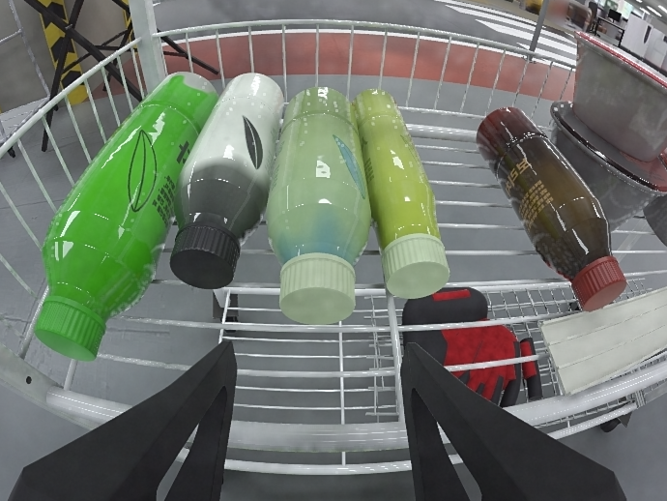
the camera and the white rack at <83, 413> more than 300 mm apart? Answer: no
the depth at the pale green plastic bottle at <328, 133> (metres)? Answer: Roughly 0.173 m from the viewpoint.
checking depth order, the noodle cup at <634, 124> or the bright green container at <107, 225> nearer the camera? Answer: It looks like the bright green container is nearer.
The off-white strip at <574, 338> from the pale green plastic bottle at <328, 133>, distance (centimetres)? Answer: Best guess: 17.7 cm.
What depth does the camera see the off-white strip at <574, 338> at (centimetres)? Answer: The camera is 14.8 cm from the off-white strip at <574, 338>.
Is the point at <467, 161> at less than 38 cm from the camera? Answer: no
